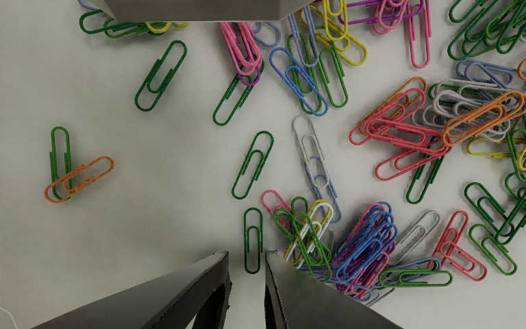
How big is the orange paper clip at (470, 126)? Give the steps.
True size ≈ 3.2 cm
Edges: (442, 143), (522, 95)
Size in pixels = √((522 − 442)² + (143 − 95)²) = 93 px
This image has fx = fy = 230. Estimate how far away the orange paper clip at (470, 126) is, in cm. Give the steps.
Distance from the camera = focal length × true size / size in pixels = 230 × 3.2 / 93 = 7.9 cm
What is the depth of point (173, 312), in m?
0.042
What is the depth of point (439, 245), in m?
0.101
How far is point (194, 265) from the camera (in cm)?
7.1
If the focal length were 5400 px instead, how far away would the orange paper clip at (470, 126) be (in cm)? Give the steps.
Distance from the camera = focal length × true size / size in pixels = 5400 × 3.2 / 93 = 185.8 cm
